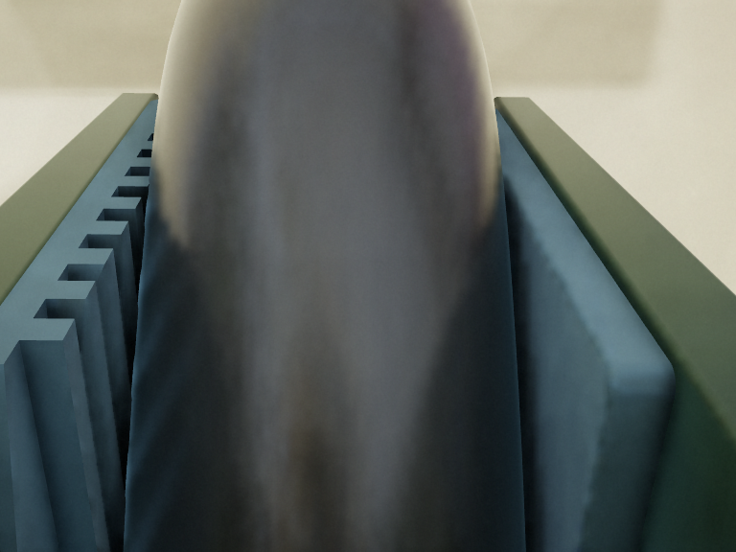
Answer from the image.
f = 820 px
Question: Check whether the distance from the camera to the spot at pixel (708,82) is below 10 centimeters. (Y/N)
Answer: N

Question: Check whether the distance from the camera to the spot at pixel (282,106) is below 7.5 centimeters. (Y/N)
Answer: Y

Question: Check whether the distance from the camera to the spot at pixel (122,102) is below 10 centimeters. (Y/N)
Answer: Y

